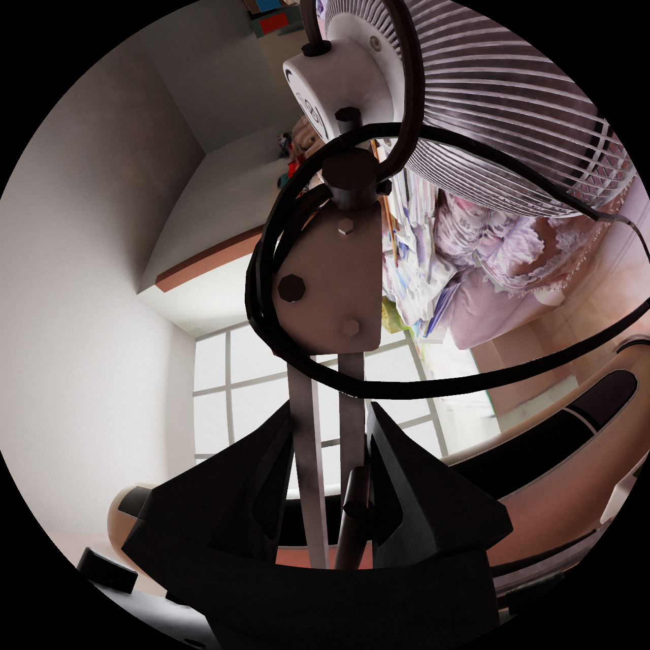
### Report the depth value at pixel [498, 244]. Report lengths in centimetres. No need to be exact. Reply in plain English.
The distance between the lens and pixel [498, 244] is 39 centimetres.

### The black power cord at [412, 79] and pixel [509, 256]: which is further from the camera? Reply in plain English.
For the black power cord at [412, 79] versus pixel [509, 256], the deeper object is pixel [509, 256].

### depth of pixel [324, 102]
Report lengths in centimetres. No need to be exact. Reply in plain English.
From the lens, pixel [324, 102] is about 6 centimetres away.

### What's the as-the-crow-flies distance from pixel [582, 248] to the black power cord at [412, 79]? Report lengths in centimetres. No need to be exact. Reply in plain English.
From pixel [582, 248] to the black power cord at [412, 79] it is 68 centimetres.

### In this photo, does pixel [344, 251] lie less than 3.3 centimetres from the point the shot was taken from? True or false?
false

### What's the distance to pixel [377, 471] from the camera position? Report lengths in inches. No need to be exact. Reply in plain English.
Pixel [377, 471] sits 3 inches from the camera.

